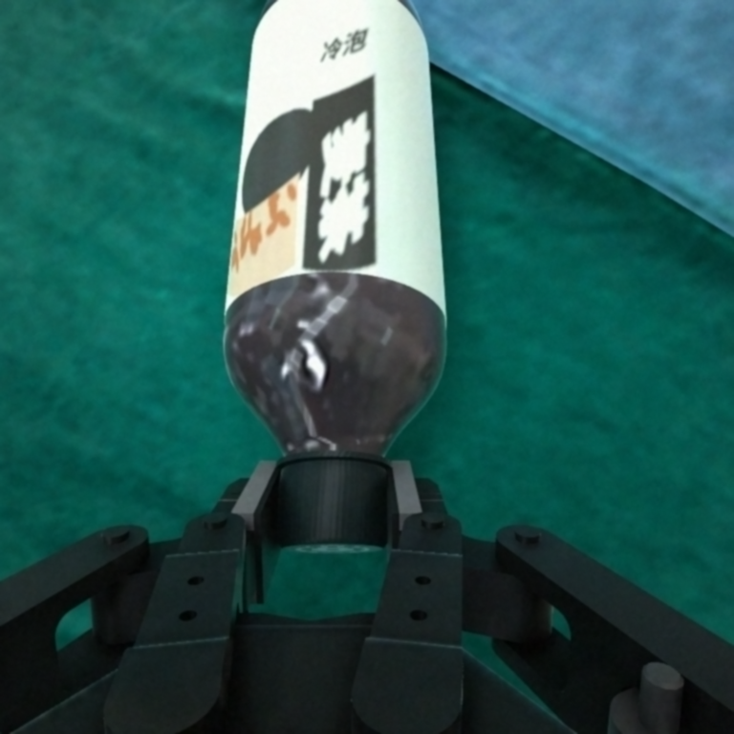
Q1. Which of the dark brown bottle @ x=375, y=309 or point x=535, y=442 is the shorter distance from the camera? Tell me briefly.
A1. The dark brown bottle @ x=375, y=309 is nearer.

Q2. From where this photo was taken, how far away is point x=587, y=358? A rough figure will do. Tell me briefly.
A2. 0.24 m, roughly.

Q3. Let me know the depth of point x=219, y=1. A rough figure will do. Tell me briefly.
A3. Roughly 0.26 m from the viewpoint.

Q4. what depth is point x=666, y=464 at
A rough figure will do. Tell me briefly.
A4. Somewhere near 0.24 m.

Q5. How far away does point x=706, y=582 sit from the point where this was shot? A rough figure will do. Tell me briefly.
A5. The depth is 0.24 m.

Q6. Looking at this photo, what's the depth of point x=648, y=410? A rough figure will do. Tell me briefly.
A6. Roughly 0.24 m from the viewpoint.

Q7. what is distance of point x=228, y=89 to the camera
A rough figure will do. Tell me briefly.
A7. Roughly 0.25 m from the viewpoint.

